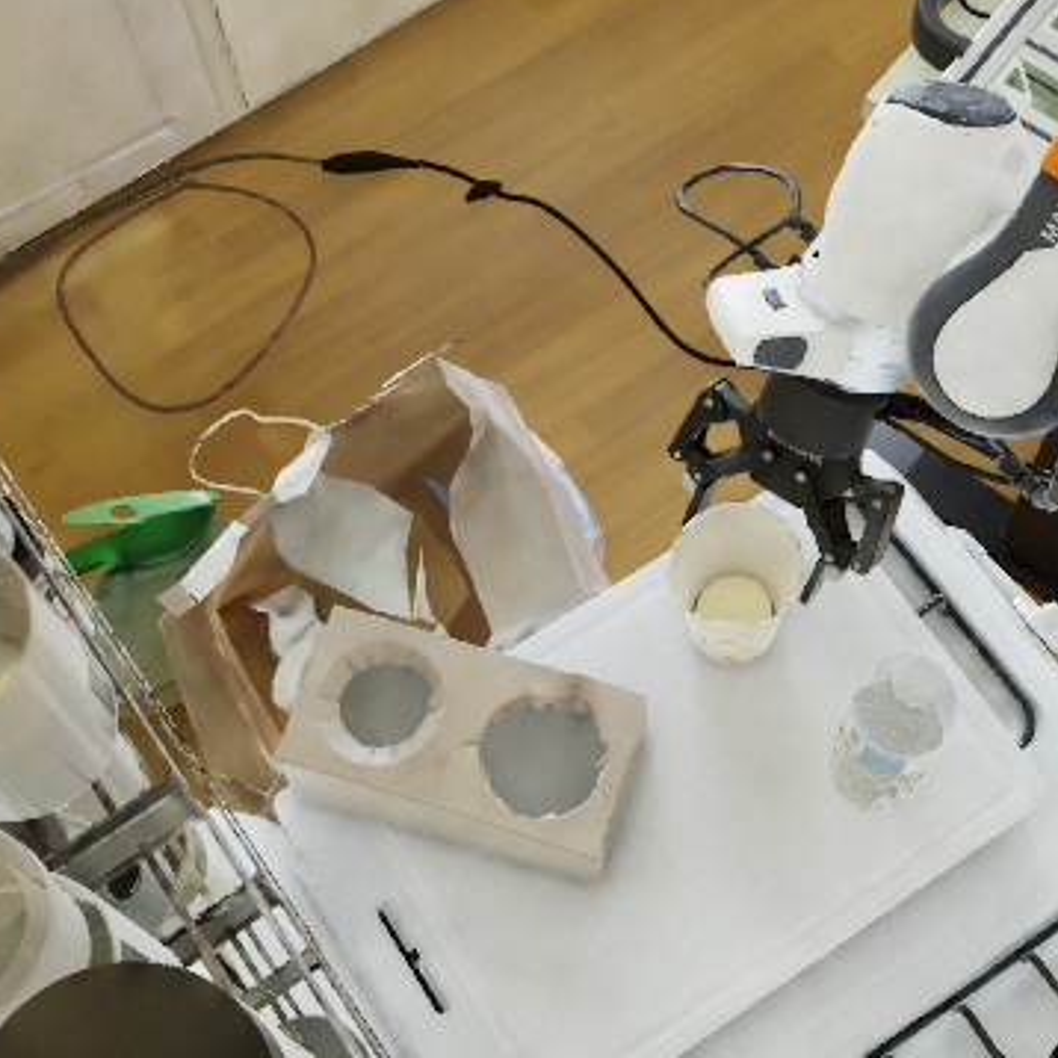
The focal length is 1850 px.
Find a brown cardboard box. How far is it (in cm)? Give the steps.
Position in the image: (568, 787)
Opposite edges: (298, 694), (631, 791)
Size in the image = √((631 − 298)² + (791 − 694)²) = 347 px
True size ≈ 22.8 cm
Depth = focal length × true size ÷ size in the image = 1850 × 22.8 ÷ 347 = 121.6 cm
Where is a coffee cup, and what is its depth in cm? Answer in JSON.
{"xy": [740, 524], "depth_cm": 123.3}
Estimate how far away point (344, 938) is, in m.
1.228
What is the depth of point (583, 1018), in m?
1.185
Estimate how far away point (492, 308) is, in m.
2.507
